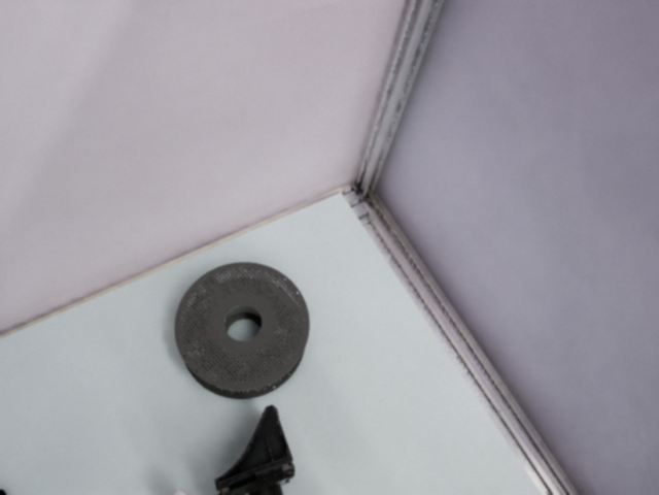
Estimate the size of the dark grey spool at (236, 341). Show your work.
Actual size ≈ 21.0 cm
Opposite edges: (219, 395), (262, 265)
Size in pixels = √((262 − 219)² + (395 − 265)²) = 137 px
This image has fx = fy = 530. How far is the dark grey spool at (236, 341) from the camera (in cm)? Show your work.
Depth = focal length × actual size / size in pixels = 530 × 21.0 / 137 = 81.2 cm
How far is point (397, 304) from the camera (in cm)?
91.4
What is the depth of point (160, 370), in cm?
81.7
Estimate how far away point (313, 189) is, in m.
0.985
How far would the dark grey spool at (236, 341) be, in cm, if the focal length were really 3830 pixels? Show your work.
Depth = focal length × actual size / size in pixels = 3830 × 21.0 / 137 = 587.1 cm
